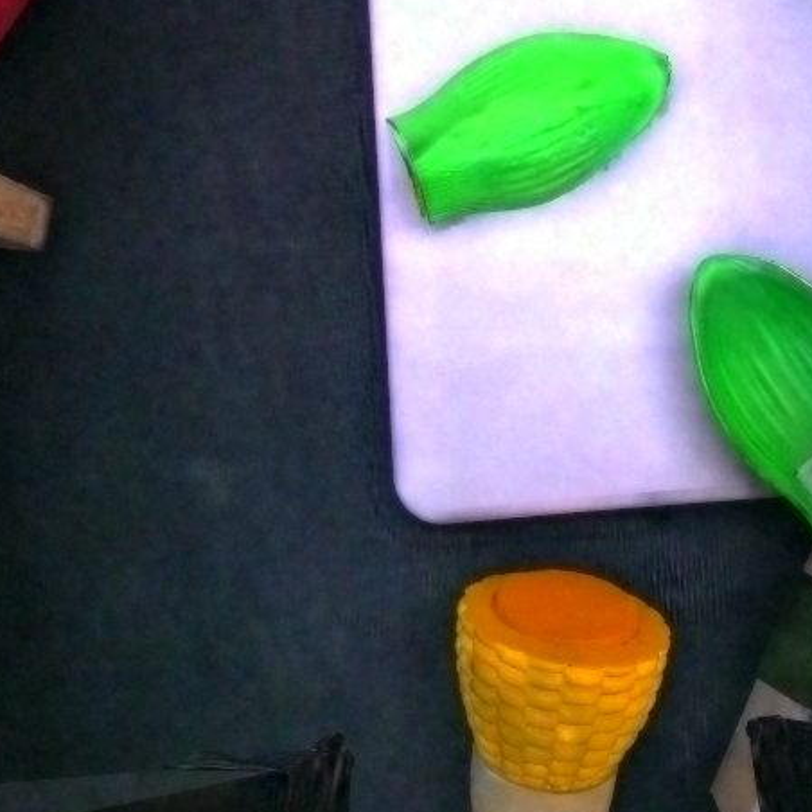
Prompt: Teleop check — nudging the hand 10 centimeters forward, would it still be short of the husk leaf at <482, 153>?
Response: no

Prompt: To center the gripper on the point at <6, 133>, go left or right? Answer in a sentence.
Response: The point at <6, 133> is positioned to the gripper's left.

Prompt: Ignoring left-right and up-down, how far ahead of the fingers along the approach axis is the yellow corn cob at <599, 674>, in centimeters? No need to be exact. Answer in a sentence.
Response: Along the tool axis, the yellow corn cob at <599, 674> sits beyond the tool tip by 3 centimeters.

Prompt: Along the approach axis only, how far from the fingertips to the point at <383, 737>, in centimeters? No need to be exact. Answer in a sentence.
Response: In the gripper's forward direction, the gap from the tips to the point at <383, 737> measures 7 centimeters.

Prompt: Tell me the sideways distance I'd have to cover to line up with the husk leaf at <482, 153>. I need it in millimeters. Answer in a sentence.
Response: With respect to the gripper tips, the lateral displacement of the husk leaf at <482, 153> is 13 millimeters left.

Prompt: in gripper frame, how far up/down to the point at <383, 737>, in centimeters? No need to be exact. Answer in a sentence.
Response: The gripper's vertical error to the point at <383, 737>, expressed in its own frame, is 3 centimeters down.

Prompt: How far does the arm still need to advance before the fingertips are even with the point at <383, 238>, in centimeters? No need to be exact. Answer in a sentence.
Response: Along the gripper's pointing direction, the point at <383, 238> lies ahead of the fingertips by 7 centimeters.

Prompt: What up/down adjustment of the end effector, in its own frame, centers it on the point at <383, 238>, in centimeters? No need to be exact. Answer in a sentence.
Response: The TCP, moving up or down in the gripper's frame to center on the point at <383, 238>, needs to go 7 centimeters up.

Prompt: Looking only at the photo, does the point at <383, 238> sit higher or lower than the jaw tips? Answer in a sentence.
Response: The point at <383, 238> is higher in the photo.

